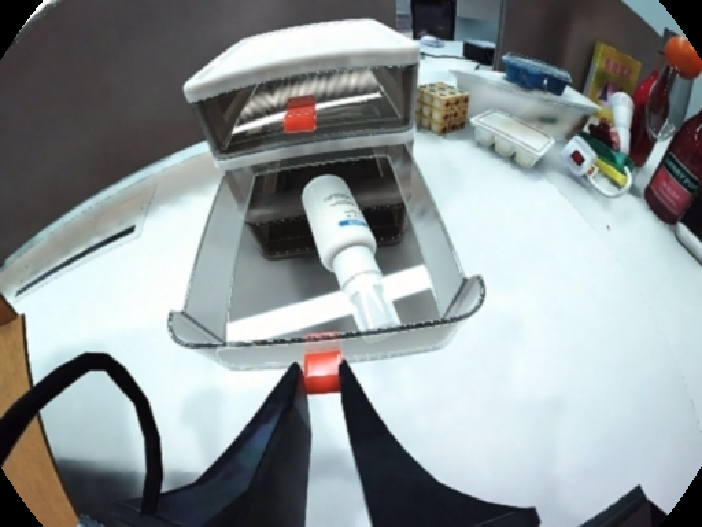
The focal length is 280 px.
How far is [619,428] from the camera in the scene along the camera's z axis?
115 millimetres

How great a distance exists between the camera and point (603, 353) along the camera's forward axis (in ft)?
0.50

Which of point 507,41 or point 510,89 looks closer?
point 510,89

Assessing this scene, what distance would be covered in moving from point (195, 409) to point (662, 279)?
48.8 cm

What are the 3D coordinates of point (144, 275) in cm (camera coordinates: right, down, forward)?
(-21.8, 1.2, 23.9)

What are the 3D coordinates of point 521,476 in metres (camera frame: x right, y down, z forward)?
(0.109, 0.136, 0.118)

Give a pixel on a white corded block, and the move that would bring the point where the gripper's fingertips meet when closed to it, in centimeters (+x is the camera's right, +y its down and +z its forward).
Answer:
(576, 159), offset (29.8, -17.5, 15.3)

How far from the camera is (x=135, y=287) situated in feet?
0.76

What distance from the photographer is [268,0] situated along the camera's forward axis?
23.2 cm

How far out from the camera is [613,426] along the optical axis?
0.12 meters

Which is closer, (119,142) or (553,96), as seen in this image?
(553,96)

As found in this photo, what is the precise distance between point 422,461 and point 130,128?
1.692 feet

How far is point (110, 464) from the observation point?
0.12 m

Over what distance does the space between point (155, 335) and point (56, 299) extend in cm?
23.9

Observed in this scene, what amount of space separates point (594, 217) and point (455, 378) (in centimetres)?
26.5

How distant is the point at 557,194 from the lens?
26.3cm

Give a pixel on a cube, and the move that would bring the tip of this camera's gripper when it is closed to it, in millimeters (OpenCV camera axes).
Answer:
[439,100], offset (123, -249, 196)

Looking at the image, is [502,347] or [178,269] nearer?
[502,347]

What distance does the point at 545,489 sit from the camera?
0.353 feet
